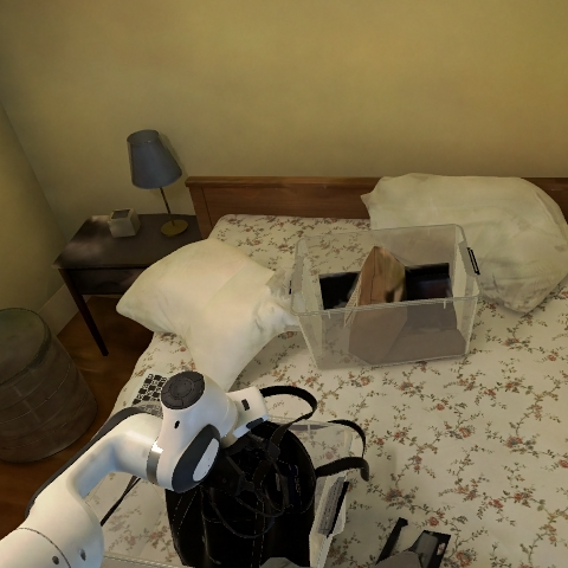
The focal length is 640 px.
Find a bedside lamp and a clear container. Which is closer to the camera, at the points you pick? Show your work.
Bedside lamp: pixel (142, 155), depth ~ 265.9 cm
Clear container: pixel (336, 342), depth ~ 184.1 cm
Comparison: 184.1 < 265.9
Closer to the camera: clear container
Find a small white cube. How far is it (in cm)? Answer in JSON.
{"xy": [123, 221], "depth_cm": 291.6}
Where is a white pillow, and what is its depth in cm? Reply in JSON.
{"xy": [208, 283], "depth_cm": 199.7}
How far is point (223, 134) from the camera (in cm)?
274.0
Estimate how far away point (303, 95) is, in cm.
253.4
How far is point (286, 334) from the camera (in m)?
2.090
